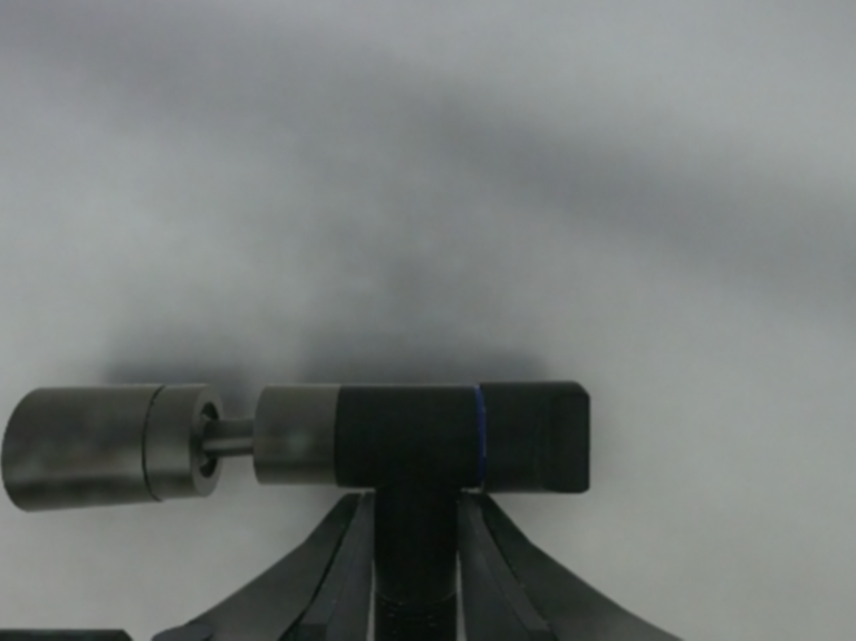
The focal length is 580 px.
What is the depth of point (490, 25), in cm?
18.1
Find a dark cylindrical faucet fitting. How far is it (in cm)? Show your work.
Pixel: (64, 459)
Endpoints: (1, 450), (333, 442)
Span in pixels = √((333 - 1)² + (450 - 442)²) = 332 px
Real span ≈ 7.0 cm
Distance = focal length × real span / span in pixels = 580 × 7.0 / 332 = 12.2 cm
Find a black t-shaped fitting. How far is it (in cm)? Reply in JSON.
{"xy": [384, 442], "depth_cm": 12.9}
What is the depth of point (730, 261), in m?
0.175
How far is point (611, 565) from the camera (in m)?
0.164
